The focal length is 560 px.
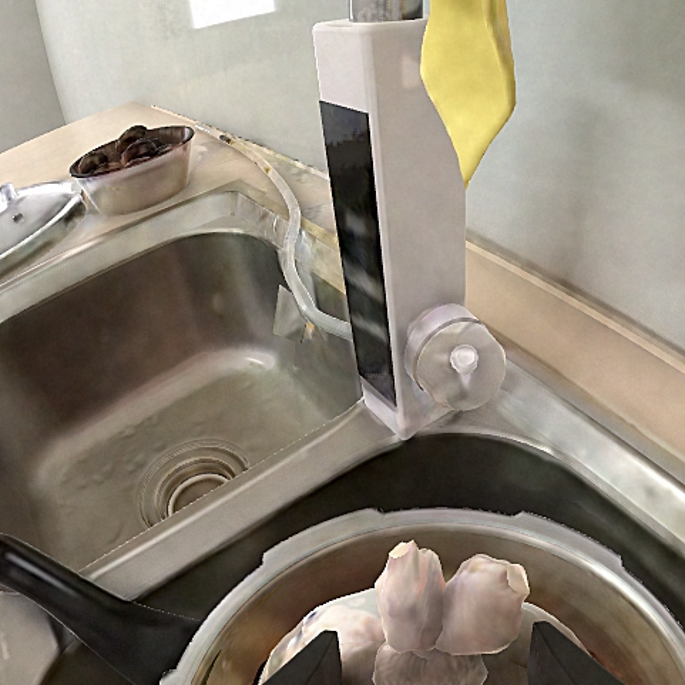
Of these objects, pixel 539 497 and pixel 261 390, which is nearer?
pixel 539 497

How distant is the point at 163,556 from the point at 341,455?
0.114 m

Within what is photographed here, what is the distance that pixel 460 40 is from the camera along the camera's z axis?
12.8cm

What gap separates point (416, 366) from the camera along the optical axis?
27.0 centimetres

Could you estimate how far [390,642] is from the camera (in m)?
0.086

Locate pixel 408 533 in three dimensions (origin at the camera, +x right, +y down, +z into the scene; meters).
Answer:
(0.033, 0.097, 0.271)

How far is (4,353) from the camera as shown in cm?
49.6

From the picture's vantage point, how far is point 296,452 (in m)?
0.314

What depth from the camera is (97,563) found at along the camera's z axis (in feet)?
0.875

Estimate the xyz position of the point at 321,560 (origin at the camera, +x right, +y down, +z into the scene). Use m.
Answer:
(-0.012, 0.107, 0.261)

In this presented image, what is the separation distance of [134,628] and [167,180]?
472mm

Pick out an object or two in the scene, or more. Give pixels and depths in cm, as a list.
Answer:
- yellow cloth (455, 46): 12.9 cm
- sink tap knob (446, 361): 25.1 cm

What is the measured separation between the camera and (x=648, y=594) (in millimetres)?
227

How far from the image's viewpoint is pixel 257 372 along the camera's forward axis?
2.113 feet

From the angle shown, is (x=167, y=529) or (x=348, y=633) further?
(x=167, y=529)

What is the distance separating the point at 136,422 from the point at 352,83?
505 millimetres

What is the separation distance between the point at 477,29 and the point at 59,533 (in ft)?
1.821
